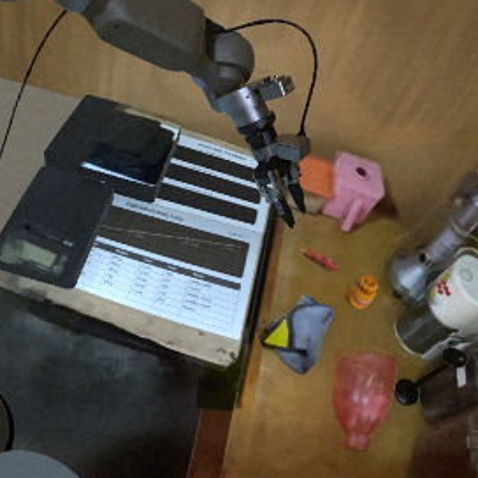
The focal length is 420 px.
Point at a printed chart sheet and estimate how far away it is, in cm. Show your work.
Position in the image: (141, 255)
Edges: (94, 242), (249, 286)
Apparent span = √((249 - 94)² + (286 - 242)²) = 161 px
Real span ≈ 26.1 cm
Depth = focal length · real span / apparent span = 420 · 26.1 / 161 = 68.1 cm
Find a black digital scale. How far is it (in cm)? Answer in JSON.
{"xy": [60, 243], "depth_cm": 57.2}
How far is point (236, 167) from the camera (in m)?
0.845
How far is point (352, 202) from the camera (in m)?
0.813
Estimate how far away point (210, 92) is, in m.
0.675
